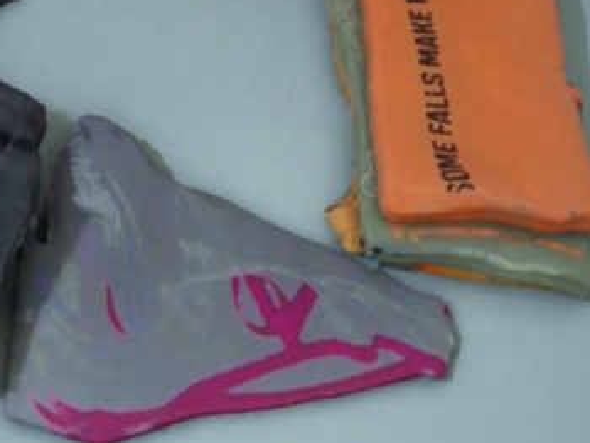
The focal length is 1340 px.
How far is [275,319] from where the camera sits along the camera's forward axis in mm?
946

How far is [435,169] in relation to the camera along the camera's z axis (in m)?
0.980

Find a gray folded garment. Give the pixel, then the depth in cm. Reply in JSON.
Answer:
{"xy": [166, 298], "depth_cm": 92.0}

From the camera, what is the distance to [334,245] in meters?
1.001

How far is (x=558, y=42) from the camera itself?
1.079m

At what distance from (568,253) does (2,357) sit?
42.2 centimetres

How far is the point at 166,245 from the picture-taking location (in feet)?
3.061

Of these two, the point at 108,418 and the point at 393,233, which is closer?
the point at 108,418

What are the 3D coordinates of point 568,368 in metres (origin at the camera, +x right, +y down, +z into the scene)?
(0.200, 0.108, 1.009)

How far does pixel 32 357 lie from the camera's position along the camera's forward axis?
87.2 cm

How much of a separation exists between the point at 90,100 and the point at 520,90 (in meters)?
0.328

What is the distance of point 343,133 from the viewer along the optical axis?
1051 mm

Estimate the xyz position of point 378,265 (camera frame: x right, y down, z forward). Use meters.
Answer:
(0.061, 0.032, 1.003)

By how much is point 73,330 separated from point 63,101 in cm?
19.4

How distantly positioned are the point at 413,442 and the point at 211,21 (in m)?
0.368

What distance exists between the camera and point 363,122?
3.336ft
